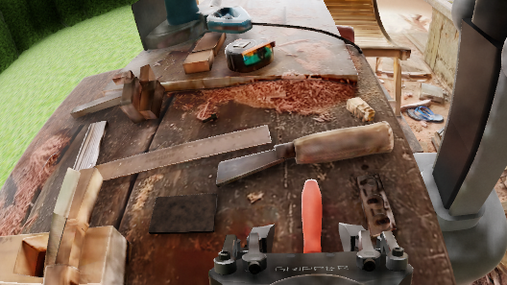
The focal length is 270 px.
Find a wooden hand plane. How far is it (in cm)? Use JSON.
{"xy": [51, 258], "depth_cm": 18.7}
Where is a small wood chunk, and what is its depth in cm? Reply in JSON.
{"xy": [360, 107], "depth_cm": 39.4}
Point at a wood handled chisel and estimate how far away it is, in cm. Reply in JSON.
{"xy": [362, 140], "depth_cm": 32.2}
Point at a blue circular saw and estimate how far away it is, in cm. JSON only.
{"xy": [163, 19], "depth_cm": 69.8}
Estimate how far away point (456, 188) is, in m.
0.67
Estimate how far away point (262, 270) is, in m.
0.11
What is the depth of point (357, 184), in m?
0.32
